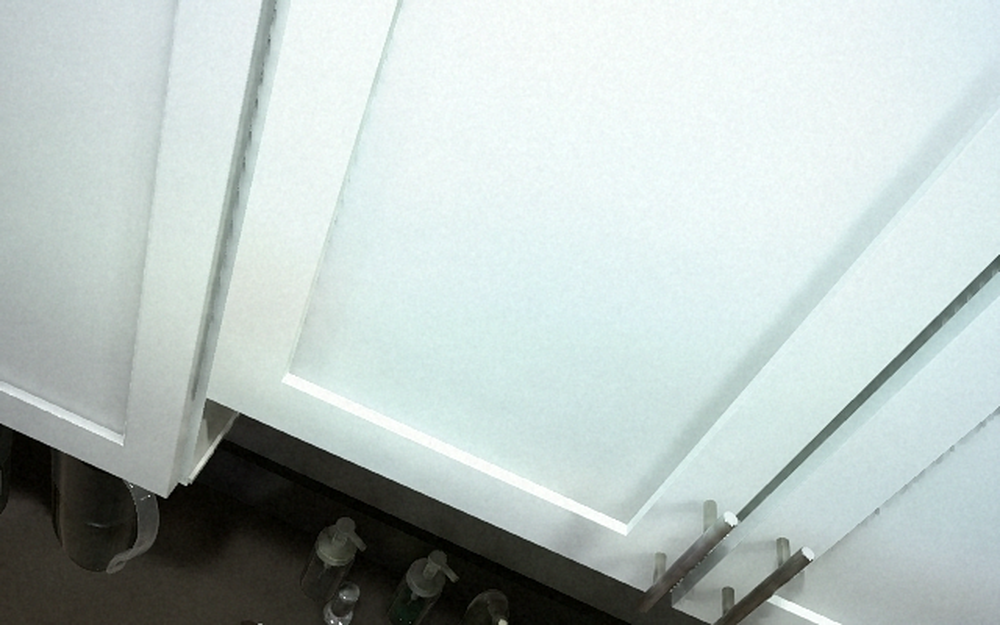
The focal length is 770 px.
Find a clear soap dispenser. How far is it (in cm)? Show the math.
Location: (424, 589)
Opposite edges: (403, 576), (434, 603)
Size in the image = sqrt((434 - 403)^2 + (603 - 576)^2) = 41 px
True size ≈ 6.0 cm
Depth = focal length * true size / size in the image = 770 * 6.0 / 41 = 112.7 cm
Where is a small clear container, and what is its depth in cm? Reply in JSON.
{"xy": [339, 616], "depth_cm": 114.8}
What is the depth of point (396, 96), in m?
0.46
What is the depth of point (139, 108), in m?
0.50
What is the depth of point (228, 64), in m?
0.46
